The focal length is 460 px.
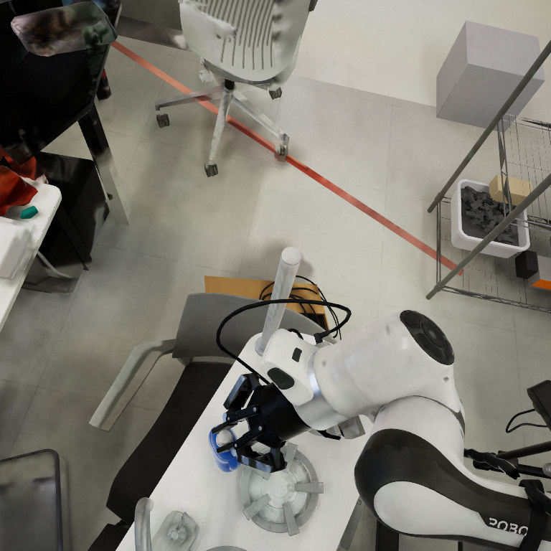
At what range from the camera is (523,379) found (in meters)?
1.863

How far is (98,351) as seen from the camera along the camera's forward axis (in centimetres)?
170.1

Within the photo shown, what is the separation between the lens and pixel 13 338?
1.684 meters

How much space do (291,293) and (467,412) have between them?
33.70 inches

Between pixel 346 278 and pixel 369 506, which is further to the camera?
pixel 346 278

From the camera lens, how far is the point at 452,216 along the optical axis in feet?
6.643

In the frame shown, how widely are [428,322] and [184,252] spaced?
155.1cm

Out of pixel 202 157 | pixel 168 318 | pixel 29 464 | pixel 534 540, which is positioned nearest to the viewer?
pixel 534 540

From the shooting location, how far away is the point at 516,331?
1.961 metres

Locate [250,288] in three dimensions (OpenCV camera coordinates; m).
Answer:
(-0.088, 0.043, 1.569)

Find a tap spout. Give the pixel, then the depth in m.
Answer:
(144,526), 0.582 m

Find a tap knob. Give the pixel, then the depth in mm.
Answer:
(175, 539), 661 mm

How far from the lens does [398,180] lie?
7.421ft

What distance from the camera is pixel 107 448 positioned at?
5.113ft

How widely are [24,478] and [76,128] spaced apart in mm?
1540

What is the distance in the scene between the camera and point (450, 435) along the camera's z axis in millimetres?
454

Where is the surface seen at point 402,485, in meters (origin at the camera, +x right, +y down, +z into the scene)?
(0.114, 0.187, 0.407)

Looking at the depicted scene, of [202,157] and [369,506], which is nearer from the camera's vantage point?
[369,506]

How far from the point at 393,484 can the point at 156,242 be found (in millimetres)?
1676
